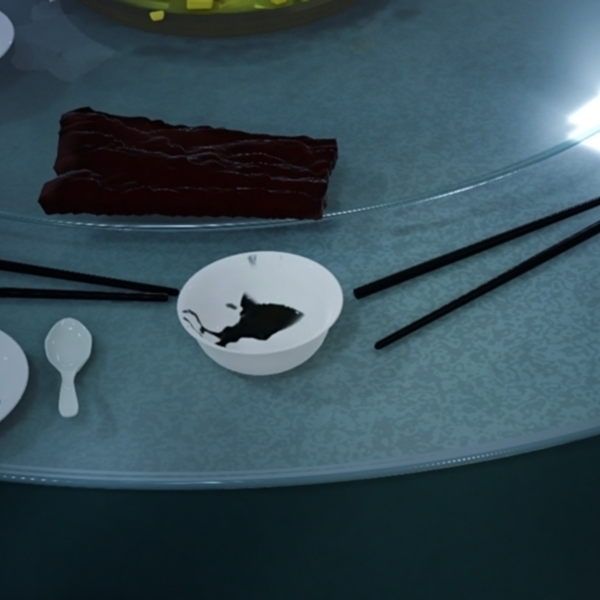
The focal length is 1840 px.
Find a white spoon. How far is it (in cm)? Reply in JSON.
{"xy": [70, 349], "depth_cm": 133.1}
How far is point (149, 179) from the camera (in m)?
1.42
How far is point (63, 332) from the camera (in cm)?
133.9
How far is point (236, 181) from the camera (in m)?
1.42
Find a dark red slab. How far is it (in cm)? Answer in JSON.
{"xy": [284, 171], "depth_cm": 143.7}
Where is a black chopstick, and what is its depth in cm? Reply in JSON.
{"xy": [92, 278], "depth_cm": 139.1}
